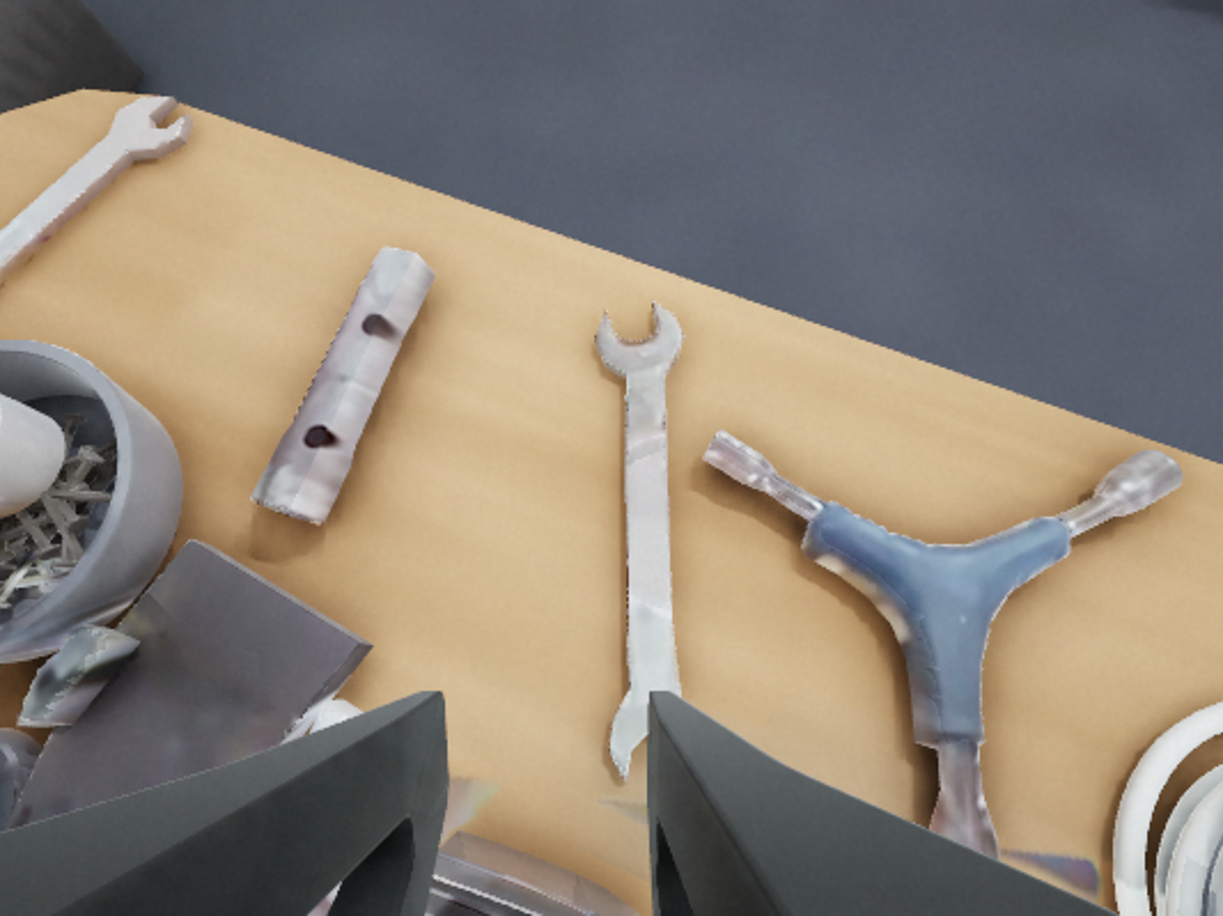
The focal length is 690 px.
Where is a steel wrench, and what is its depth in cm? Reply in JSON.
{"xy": [645, 421], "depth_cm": 18.1}
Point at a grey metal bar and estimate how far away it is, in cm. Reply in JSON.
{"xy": [361, 350], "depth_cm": 17.3}
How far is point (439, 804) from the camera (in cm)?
7.9
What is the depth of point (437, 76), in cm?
53.1
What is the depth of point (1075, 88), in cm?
52.3
